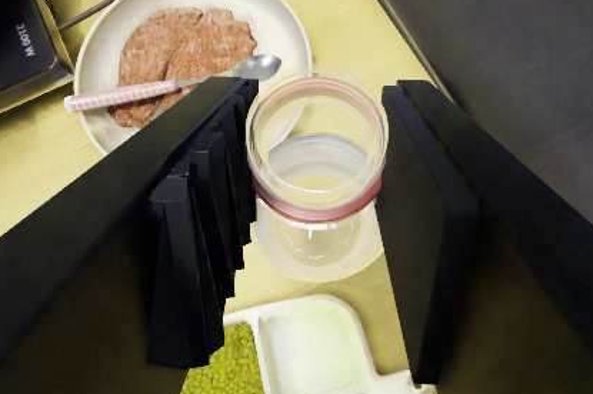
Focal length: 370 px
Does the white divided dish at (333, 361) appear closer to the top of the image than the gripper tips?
no
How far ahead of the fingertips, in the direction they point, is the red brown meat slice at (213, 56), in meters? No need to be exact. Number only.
0.28
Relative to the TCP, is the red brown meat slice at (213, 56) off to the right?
no
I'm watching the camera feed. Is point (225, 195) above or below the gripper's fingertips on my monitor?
below
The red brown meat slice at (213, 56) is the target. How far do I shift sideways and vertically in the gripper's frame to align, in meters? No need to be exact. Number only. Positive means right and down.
(-0.10, 0.03)
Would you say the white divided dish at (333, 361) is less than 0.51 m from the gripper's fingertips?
yes
